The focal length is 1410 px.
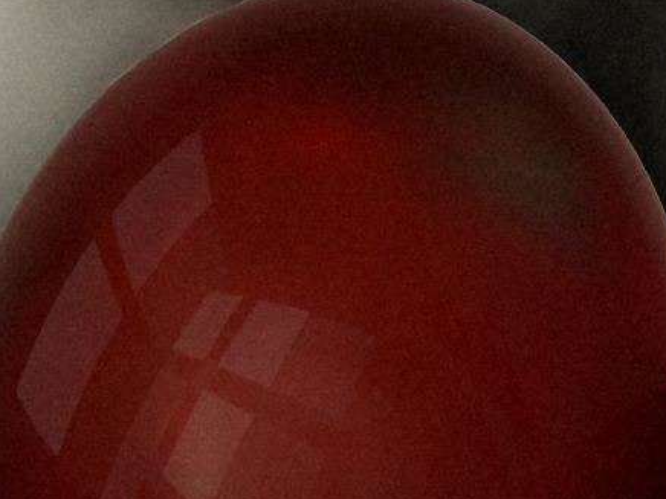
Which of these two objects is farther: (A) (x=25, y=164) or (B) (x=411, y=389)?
(A) (x=25, y=164)

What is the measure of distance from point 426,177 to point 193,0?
51mm

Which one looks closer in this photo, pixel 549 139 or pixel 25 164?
pixel 549 139

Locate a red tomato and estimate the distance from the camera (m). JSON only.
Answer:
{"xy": [417, 487], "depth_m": 0.089}

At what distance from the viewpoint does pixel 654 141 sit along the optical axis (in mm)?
145

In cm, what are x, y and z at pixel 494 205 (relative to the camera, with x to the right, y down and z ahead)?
(1.1, -0.3, 9.6)

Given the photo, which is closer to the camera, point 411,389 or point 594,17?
point 411,389

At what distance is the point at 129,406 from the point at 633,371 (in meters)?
0.03

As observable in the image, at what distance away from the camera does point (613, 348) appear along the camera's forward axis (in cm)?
9.6

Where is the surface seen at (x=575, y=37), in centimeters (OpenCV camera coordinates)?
(2.4, -2.1, 14.2)

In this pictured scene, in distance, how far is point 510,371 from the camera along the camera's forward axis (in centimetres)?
9.2

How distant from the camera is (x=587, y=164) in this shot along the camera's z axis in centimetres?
10.1

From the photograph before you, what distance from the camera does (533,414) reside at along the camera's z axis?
0.09 meters

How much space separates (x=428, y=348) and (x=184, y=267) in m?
0.02

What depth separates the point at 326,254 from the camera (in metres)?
0.09

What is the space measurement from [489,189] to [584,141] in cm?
1.0

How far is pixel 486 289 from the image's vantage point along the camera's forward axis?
3.66 inches

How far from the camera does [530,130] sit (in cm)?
10.0
